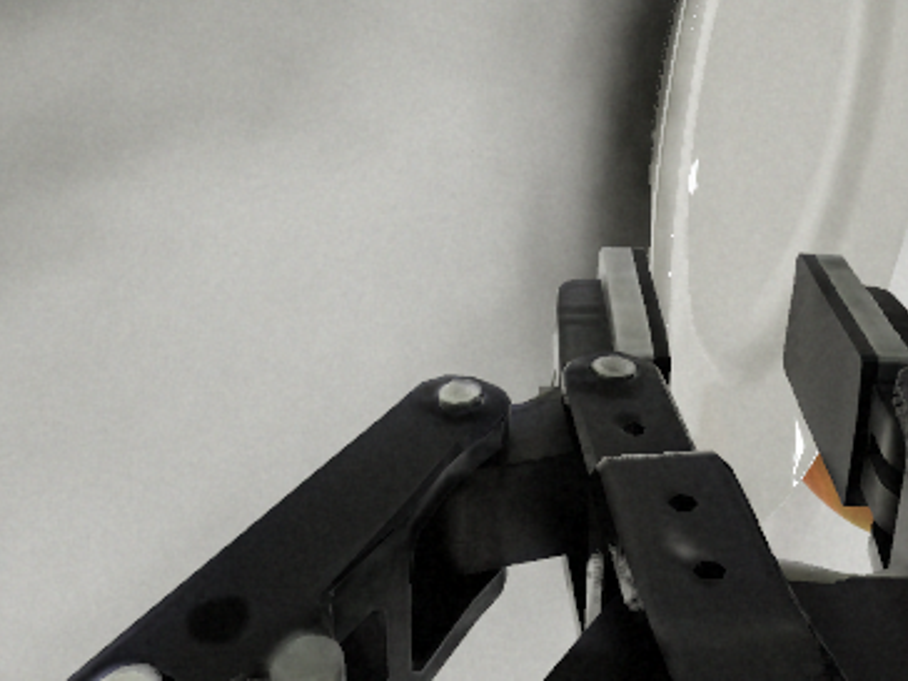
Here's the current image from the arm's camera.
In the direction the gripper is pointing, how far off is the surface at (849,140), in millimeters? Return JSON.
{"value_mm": 210}
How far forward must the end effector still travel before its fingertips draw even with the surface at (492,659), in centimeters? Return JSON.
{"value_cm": 3.6}
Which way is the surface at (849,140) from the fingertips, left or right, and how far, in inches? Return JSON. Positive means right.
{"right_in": 3.4}
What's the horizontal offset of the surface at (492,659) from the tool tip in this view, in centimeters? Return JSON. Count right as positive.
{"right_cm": -3.9}
